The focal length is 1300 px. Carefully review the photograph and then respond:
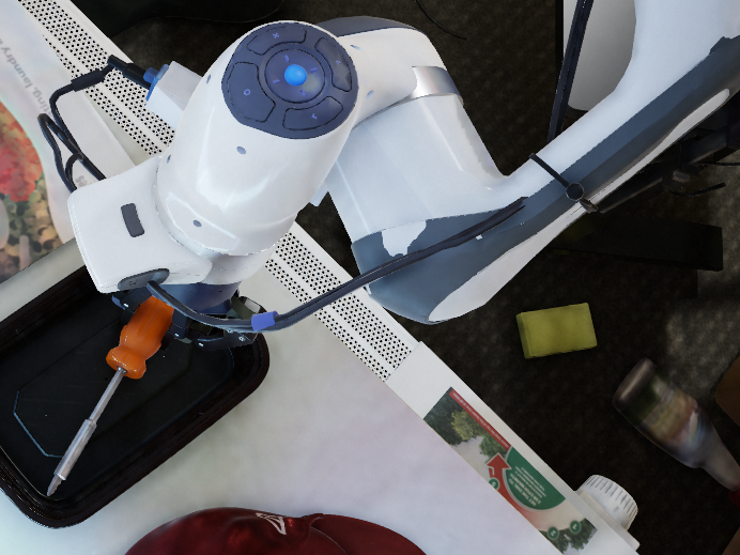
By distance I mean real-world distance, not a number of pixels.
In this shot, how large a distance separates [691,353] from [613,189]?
136.2 cm

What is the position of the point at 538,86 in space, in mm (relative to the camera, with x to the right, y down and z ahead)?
(268, -304, 2073)

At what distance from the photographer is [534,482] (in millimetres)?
1261

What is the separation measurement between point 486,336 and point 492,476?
711mm

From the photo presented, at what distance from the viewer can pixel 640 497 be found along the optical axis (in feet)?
6.453

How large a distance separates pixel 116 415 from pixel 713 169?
140.6 centimetres

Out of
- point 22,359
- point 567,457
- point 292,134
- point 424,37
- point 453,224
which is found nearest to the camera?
point 292,134

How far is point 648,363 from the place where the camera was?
1970 millimetres

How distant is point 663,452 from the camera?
1.995 m

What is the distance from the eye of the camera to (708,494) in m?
2.002

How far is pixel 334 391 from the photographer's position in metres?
1.046

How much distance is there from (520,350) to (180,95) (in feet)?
3.896

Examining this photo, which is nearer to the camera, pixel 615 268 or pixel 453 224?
pixel 453 224

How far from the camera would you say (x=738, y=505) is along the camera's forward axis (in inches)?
77.97

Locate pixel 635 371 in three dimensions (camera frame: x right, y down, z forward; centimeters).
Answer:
(40.3, 14.3, 197.5)

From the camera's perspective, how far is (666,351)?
203.6 cm

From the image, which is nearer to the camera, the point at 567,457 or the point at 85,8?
the point at 85,8
